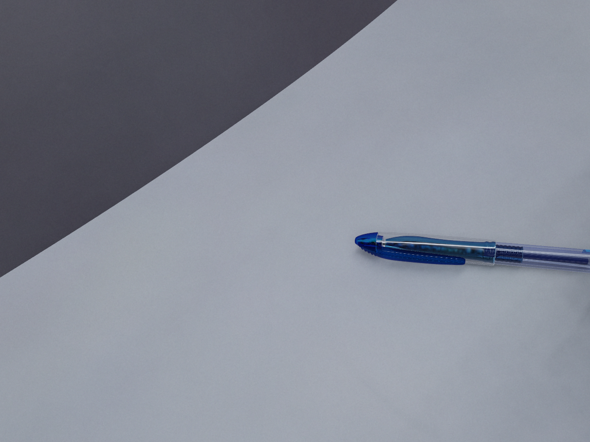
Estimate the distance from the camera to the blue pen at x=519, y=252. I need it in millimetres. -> Its depth is about 213 mm.
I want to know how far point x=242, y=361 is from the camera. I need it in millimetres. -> The camera is 215 mm from point x=242, y=361.
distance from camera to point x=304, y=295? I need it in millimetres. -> 233 mm.
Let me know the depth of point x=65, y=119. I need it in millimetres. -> Roughly 595 mm from the viewpoint.
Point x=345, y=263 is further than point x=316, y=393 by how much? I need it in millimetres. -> Around 44 mm deeper.
